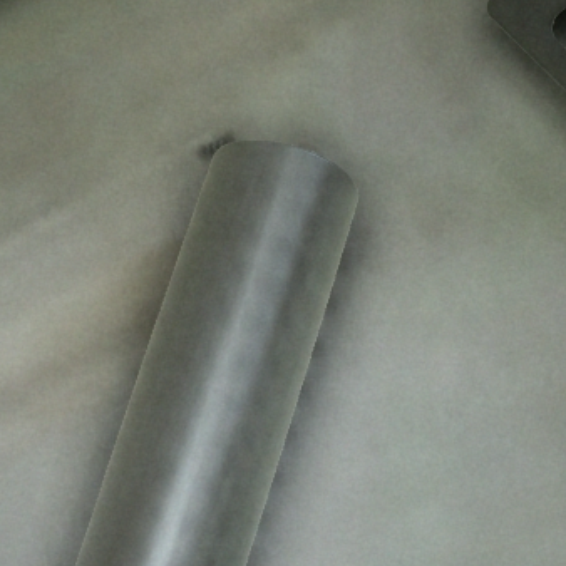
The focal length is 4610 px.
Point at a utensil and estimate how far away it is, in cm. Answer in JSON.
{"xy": [169, 526], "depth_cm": 59.9}
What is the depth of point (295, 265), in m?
0.618
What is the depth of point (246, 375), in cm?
60.9
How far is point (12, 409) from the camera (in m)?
0.634
